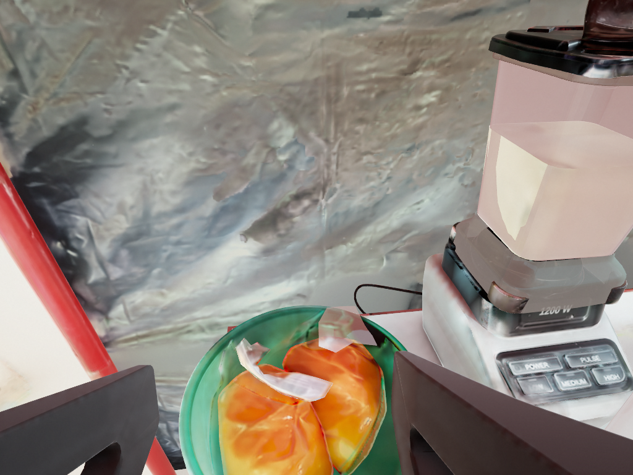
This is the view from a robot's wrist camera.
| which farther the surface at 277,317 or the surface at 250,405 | surface at 277,317 |
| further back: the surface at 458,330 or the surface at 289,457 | surface at 458,330 |
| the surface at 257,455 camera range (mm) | 388 |
